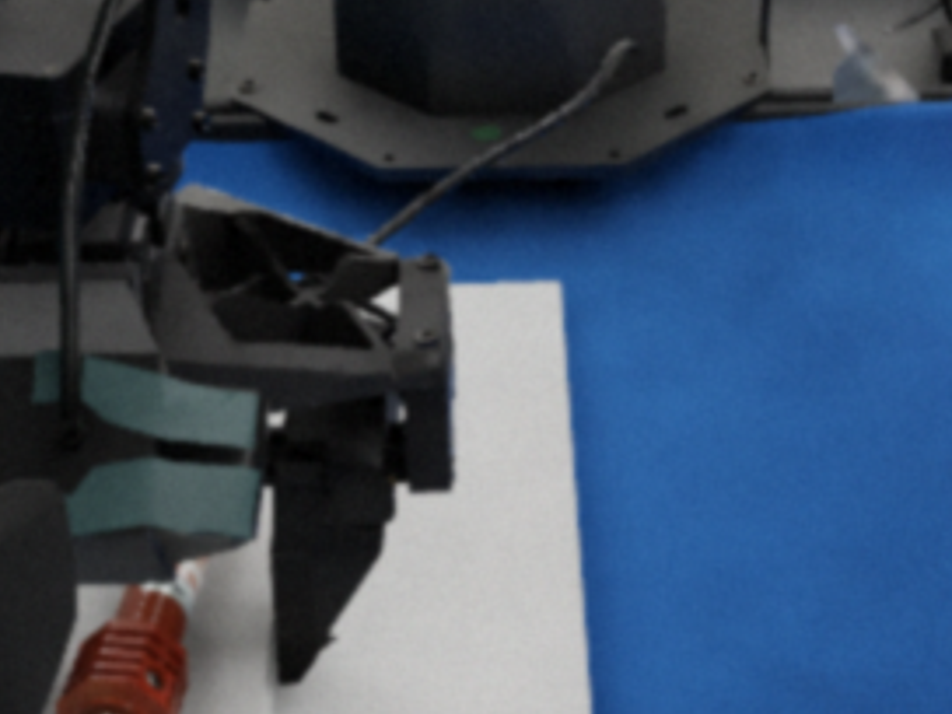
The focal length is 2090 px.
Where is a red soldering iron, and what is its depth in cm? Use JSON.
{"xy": [110, 680], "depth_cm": 45.7}
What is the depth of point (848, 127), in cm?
77.8
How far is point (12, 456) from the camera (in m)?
0.351
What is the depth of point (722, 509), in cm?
60.4
